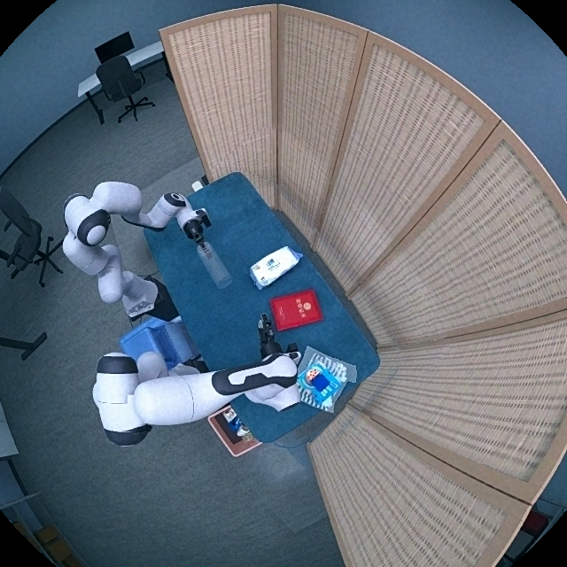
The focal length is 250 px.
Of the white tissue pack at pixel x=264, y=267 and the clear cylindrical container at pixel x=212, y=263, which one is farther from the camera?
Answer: The white tissue pack
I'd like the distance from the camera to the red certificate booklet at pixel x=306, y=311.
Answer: Approx. 116.9 cm
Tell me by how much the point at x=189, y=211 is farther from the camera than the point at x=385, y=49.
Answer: Approx. 50.7 cm
